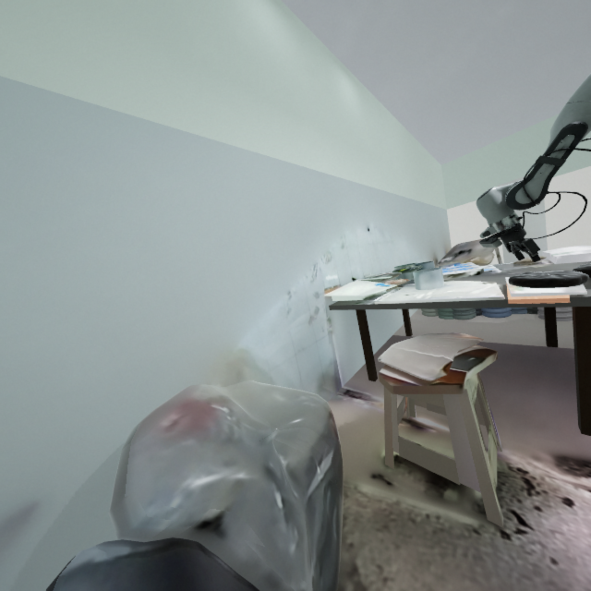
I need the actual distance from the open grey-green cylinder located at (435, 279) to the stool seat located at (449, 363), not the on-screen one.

Around 0.677 m, point to point.

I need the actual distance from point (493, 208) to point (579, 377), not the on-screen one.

Around 0.792 m, point to point.

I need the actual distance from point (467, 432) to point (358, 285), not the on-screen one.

Around 1.021 m, point to point.

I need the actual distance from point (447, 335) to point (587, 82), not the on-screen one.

Around 0.922 m, point to point.

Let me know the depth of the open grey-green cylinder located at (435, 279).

1.230 m from the camera.

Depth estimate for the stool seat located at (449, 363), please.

Looks like 0.729 m.

